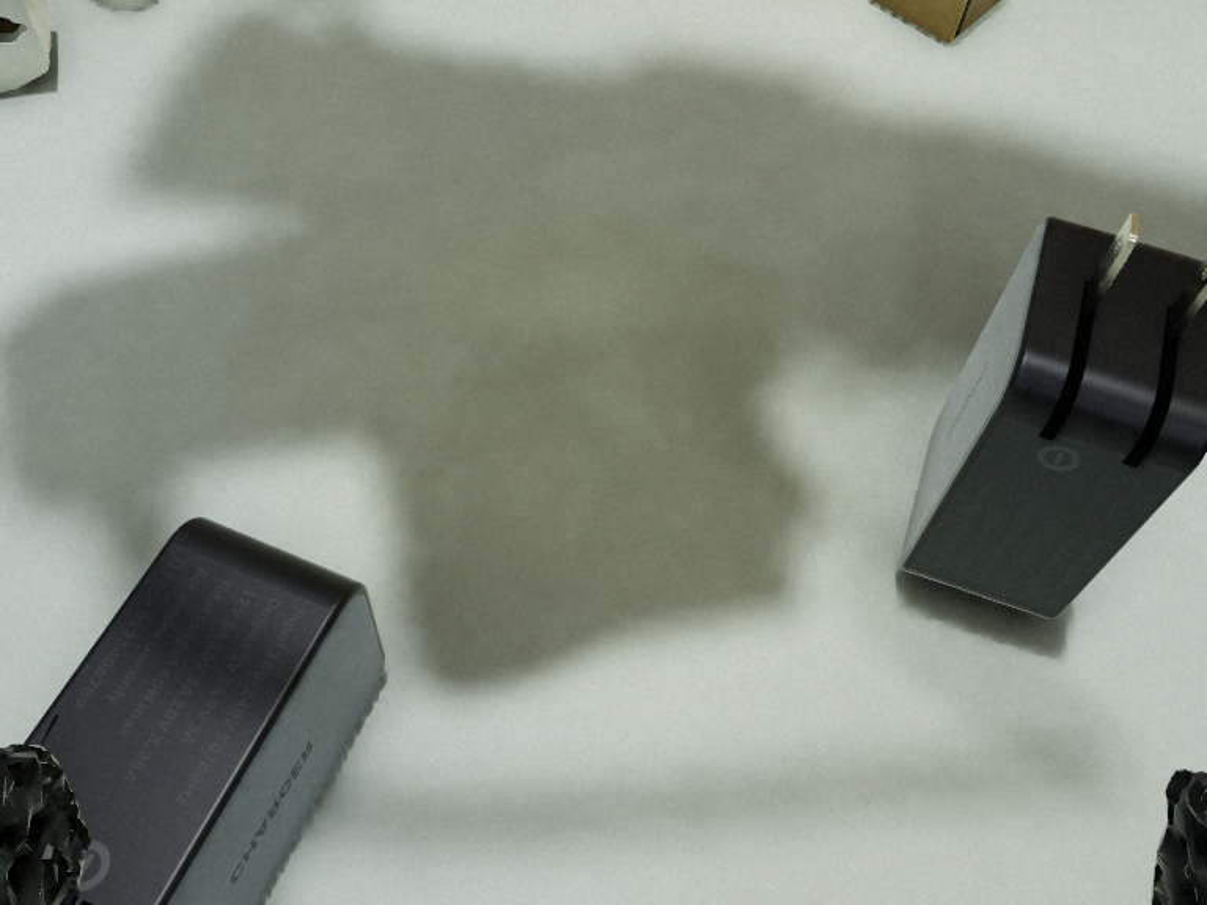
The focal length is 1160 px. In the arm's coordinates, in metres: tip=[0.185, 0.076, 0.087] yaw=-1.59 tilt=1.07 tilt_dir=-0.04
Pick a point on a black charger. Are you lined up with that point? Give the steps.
Black charger: at (1009, 457)
Spot straight below the gripper: below the picture
Error right in the picture ≈ 0.064 m
Error up in the picture ≈ 0.071 m
Picture right, in the arm's axes = (cos(yaw), sin(yaw)) = (cos(-1.59), sin(-1.59)) = (-0.019, -1.000)
Picture up, in the arm's axes = (-sin(yaw), cos(yaw)) = (1.000, -0.019)
Move = error right × picture right + error up × picture up = 0.064 × (-0.019, -1.000) + 0.071 × (1.000, -0.019) = (0.070, -0.065) m
Goal = tip + move = (0.185, 0.076) + (0.070, -0.065) = (0.255, 0.011) m
Length of the move = √(0.070² + (-0.065)²) = 0.096 m
Lined up (within 0.02 m)? 0.096 ≥ 0.02, so no
